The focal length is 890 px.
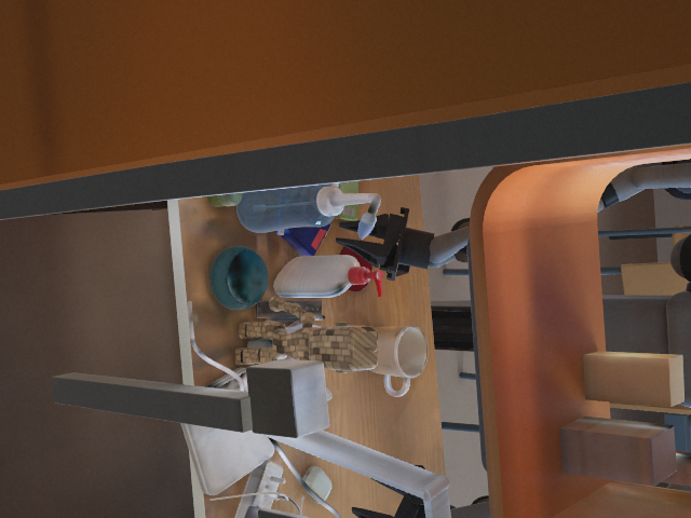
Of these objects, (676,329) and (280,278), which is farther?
(676,329)

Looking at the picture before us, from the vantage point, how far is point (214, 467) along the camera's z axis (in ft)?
4.07

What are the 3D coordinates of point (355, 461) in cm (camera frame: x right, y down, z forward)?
(1.2, 24.6, 107.9)

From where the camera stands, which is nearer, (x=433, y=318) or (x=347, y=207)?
(x=347, y=207)

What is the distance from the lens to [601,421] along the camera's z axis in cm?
99.9

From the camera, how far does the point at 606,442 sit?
37.37 inches

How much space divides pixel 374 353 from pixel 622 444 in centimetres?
34.9

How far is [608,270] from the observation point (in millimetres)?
2525

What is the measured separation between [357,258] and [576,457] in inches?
24.30

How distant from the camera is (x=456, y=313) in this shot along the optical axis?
1984 mm

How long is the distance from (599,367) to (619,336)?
0.62 meters

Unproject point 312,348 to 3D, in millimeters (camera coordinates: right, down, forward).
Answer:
(-44, 118, 1181)

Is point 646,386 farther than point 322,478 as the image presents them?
No

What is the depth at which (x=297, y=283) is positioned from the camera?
51.91 inches

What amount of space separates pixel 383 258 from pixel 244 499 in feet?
1.34

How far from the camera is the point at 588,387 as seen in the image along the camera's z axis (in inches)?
40.48

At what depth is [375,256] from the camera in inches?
52.53
